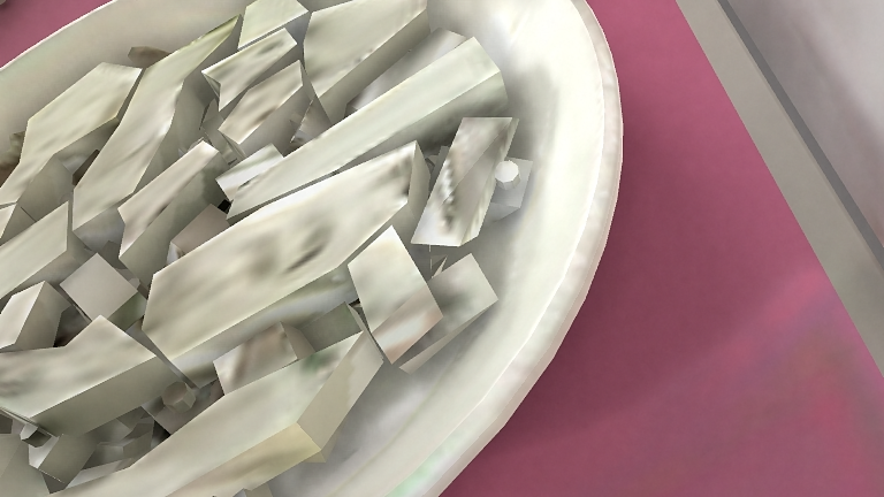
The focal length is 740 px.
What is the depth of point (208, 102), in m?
0.216
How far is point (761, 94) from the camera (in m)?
0.194
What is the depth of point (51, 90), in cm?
23.2
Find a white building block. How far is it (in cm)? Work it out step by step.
Pixel: (47, 376)
Edge pixels: (70, 341), (101, 424)
Size in the image = sqrt((101 - 70)^2 + (424 - 341)^2) = 89 px
Actual size ≈ 1.8 cm
Distance from the camera = focal length * actual size / size in the image = 740 * 1.8 / 89 = 15.0 cm
